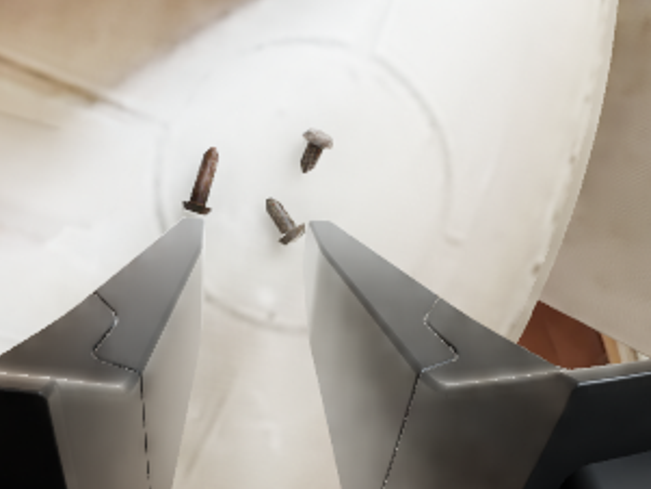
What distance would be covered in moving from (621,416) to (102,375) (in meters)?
0.04

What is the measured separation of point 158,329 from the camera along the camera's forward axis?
6.5 cm

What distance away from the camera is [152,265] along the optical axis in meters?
0.08

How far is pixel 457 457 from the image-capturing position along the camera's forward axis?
0.174 feet

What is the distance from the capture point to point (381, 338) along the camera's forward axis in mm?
70

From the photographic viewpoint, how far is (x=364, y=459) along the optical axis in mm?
77

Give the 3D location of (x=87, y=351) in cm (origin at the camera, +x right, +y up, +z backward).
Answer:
(-2.4, -1.1, -5.8)

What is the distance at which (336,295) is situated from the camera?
0.09m

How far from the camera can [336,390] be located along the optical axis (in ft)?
0.29

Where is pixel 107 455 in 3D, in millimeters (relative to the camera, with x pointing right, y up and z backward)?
(-17, -18, -46)

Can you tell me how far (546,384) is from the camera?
41 mm

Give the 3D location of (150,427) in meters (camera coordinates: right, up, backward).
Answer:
(-0.018, -0.020, -0.063)

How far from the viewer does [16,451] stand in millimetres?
34

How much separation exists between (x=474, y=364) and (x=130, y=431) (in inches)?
1.37
